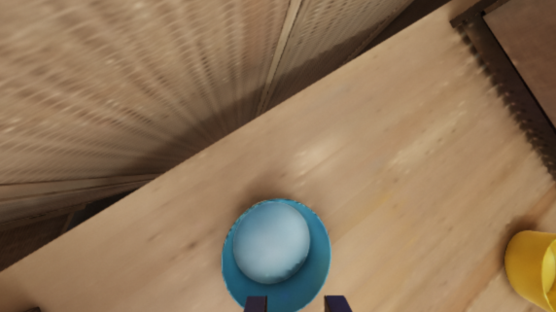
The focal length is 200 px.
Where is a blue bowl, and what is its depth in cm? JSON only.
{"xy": [262, 265], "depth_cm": 24.6}
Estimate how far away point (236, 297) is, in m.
0.200
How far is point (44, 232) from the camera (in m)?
0.722
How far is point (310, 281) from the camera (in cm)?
22.8
